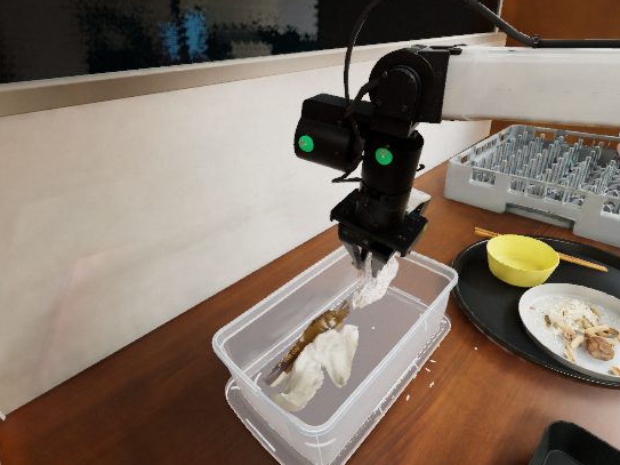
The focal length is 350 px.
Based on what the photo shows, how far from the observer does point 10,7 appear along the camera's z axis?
0.399m

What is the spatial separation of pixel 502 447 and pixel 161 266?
20.80 inches

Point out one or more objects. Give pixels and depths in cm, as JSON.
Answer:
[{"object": "yellow bowl", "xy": [525, 266], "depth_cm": 64.3}, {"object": "grey dishwasher rack", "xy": [582, 215], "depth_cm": 70.5}]

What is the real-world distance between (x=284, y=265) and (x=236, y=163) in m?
0.234

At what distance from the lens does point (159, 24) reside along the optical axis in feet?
1.638

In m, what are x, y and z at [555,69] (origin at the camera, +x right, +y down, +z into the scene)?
(0.179, -0.120, 0.236)

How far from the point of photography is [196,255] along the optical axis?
0.614 meters

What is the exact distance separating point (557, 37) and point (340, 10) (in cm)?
90.0

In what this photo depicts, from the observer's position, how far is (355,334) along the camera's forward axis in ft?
1.569

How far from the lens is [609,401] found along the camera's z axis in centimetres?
41.7

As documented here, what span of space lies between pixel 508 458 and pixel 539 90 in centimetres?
38.3

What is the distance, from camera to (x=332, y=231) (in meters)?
0.831

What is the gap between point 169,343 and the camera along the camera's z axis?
574 mm

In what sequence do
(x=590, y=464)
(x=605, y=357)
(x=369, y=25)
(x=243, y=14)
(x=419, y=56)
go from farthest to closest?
(x=369, y=25) > (x=243, y=14) > (x=605, y=357) > (x=590, y=464) > (x=419, y=56)

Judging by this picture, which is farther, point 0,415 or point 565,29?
point 565,29

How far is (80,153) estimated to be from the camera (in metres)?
0.449

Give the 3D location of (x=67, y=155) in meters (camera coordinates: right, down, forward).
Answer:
(-0.291, -0.095, 0.441)

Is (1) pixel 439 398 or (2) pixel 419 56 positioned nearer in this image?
(2) pixel 419 56
